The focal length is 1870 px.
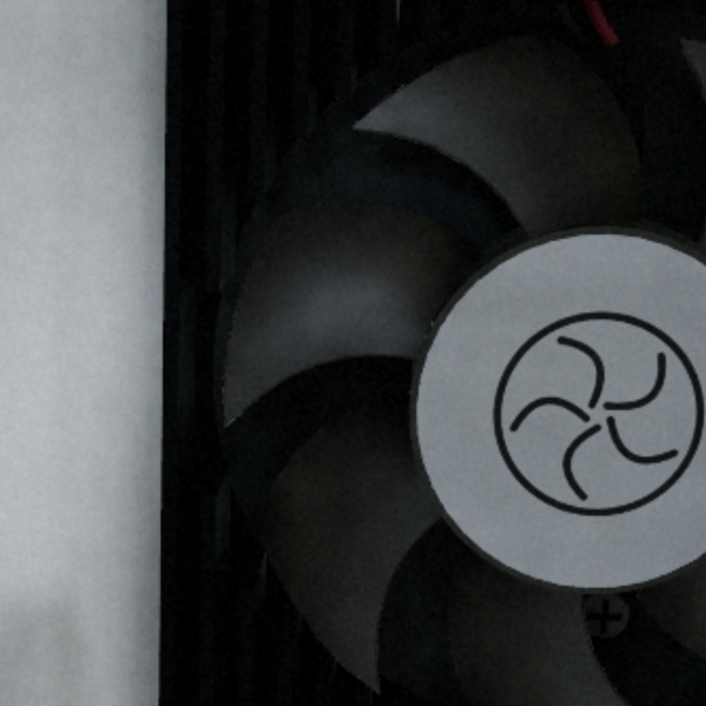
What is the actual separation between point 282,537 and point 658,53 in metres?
0.040

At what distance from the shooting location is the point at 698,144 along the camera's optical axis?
12.3cm

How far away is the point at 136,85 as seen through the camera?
0.127 meters

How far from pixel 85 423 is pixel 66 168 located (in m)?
0.018

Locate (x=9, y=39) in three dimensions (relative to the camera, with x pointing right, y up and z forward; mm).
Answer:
(-23, 21, 127)

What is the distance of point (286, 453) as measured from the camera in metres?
0.129

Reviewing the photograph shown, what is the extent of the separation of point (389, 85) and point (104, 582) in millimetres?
41

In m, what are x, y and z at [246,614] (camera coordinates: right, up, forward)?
(-0.007, -0.017, 0.122)

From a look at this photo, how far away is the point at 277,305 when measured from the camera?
11.9 cm

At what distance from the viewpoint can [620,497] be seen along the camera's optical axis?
119mm

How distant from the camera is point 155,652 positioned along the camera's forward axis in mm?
136

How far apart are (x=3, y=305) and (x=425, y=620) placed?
37mm

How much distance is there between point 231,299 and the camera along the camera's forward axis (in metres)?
0.127

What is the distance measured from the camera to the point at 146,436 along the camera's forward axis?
0.133 metres

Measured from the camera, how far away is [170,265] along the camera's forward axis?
0.118m

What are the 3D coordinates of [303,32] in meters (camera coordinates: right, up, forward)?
(-0.003, 0.019, 0.114)
